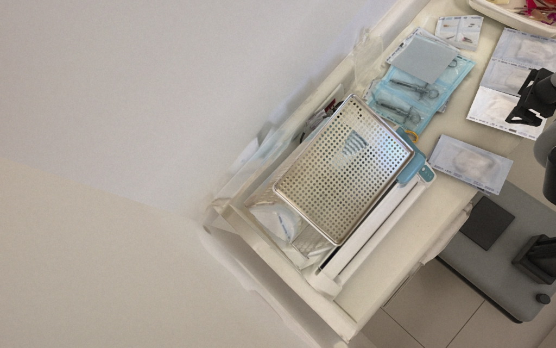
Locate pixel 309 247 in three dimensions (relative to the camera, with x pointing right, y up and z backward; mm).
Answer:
(82, -192, -839)

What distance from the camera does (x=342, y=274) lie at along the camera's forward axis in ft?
2.617

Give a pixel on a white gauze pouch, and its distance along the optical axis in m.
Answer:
[485, 167], 0.830 m

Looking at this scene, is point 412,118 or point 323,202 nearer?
point 323,202

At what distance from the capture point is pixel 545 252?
115.4 cm

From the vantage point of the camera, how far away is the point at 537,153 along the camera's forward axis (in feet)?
1.553

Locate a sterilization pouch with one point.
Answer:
(419,55)

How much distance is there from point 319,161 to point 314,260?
0.807 feet

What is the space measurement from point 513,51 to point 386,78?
0.348 meters

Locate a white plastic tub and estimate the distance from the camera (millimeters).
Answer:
[522,23], 894 millimeters

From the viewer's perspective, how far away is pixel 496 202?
56.62 inches

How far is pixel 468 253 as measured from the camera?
1.406 metres

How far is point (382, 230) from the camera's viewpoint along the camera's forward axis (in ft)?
2.643

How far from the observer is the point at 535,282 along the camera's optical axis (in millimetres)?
1323

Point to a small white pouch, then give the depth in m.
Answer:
[467, 36], 0.968 m

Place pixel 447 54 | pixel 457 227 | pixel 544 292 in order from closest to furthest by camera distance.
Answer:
1. pixel 457 227
2. pixel 447 54
3. pixel 544 292

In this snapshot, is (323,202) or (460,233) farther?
(460,233)

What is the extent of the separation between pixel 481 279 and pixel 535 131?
31.33 inches

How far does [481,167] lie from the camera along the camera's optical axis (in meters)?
0.831

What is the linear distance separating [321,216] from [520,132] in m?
0.583

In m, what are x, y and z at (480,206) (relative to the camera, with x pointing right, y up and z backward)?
(0.909, -0.145, -1.442)

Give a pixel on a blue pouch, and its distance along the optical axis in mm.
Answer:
[410,110], 932 mm

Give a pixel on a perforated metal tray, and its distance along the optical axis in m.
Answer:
(297, 160), 0.746 m
